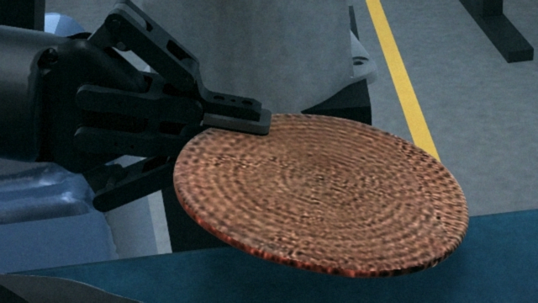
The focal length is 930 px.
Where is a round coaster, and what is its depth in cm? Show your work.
Position in the image: (314, 183)
Edges: (174, 164), (468, 223)
Size in pixels = √((468 - 174)² + (223 - 164)²) = 300 px
Real size ≈ 15.3 cm
Depth = focal length · real size / size in pixels = 930 · 15.3 / 300 = 47.4 cm
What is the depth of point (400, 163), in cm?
51.3
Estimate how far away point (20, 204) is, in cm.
70.7
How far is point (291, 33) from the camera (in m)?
0.635
